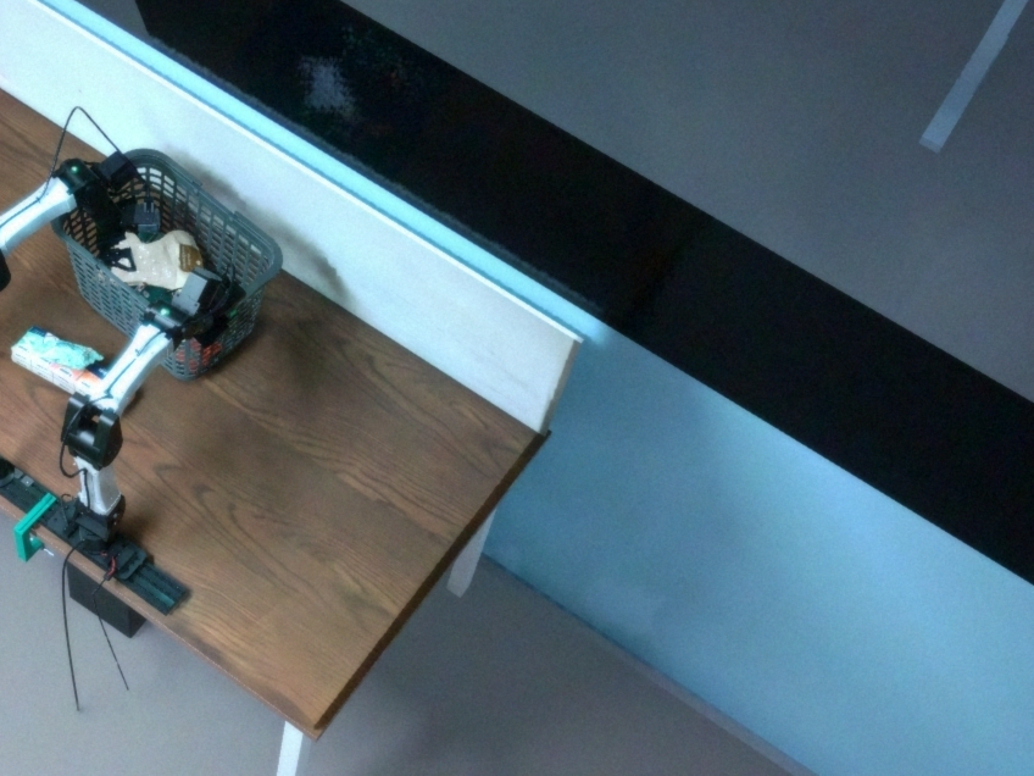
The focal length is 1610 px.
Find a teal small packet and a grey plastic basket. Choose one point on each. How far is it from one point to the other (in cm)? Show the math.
Teal small packet: at (73, 361), depth ≈ 327.0 cm
Grey plastic basket: at (177, 175), depth ≈ 338.0 cm
Difference in the image plane ≈ 43.3 cm
Depth difference = 338.0 − 327.0 = 11.0 cm
Distance = √(difference in the image plane² + depth difference²) = √(43.3² + 11.0²) = 44.7 cm
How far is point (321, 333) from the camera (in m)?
3.52
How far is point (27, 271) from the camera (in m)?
3.52
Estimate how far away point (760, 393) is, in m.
3.02
